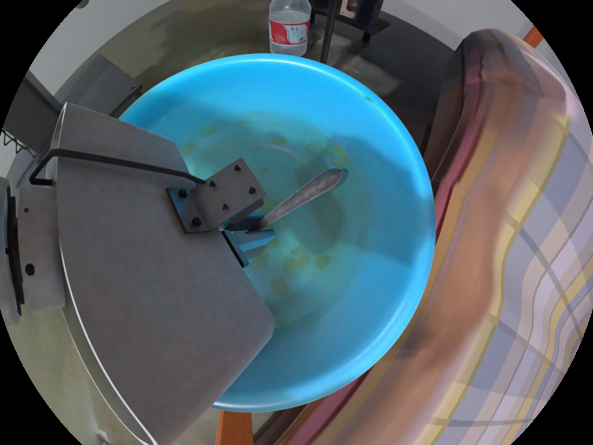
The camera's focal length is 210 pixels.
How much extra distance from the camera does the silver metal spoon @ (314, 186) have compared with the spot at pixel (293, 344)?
3.6 cm

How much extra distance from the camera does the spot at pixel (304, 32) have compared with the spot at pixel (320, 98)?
38.0 cm

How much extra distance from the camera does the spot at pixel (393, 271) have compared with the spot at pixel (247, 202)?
6.6 cm

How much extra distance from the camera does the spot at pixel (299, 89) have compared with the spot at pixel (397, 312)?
8.6 cm

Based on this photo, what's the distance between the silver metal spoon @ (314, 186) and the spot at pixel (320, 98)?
11.5 cm

